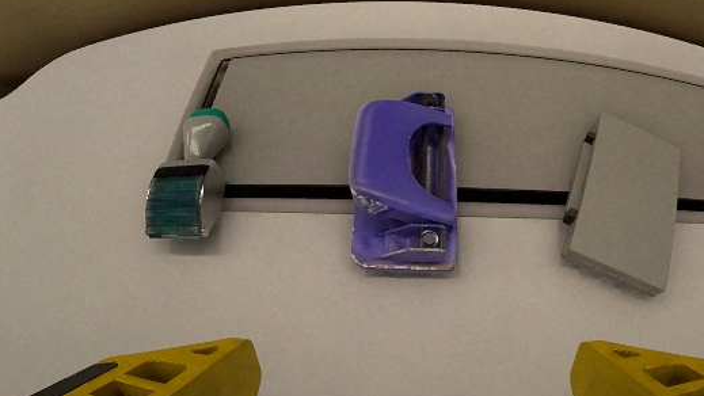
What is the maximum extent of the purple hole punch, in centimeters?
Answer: Approximately 8.4 centimeters.
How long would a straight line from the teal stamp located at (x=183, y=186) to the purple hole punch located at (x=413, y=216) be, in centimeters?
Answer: Approximately 11.6 centimeters.
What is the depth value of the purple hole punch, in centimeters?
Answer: Approximately 16.6 centimeters.
